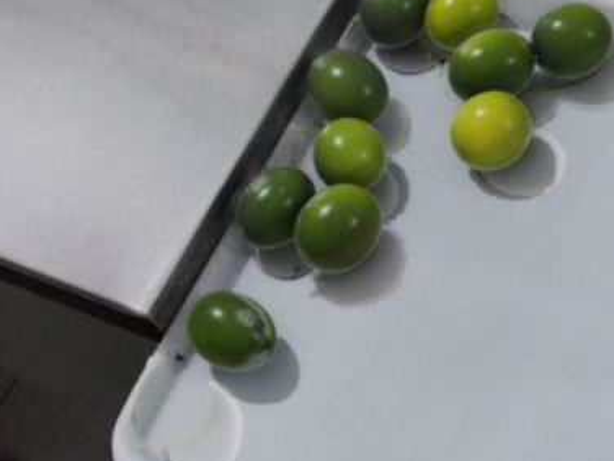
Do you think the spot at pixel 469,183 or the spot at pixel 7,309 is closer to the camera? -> the spot at pixel 469,183
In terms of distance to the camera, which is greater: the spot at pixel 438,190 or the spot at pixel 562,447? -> the spot at pixel 438,190
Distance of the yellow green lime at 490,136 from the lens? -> 80.9 cm
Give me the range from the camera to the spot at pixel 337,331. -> 81.3 cm
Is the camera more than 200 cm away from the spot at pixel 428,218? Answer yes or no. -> no
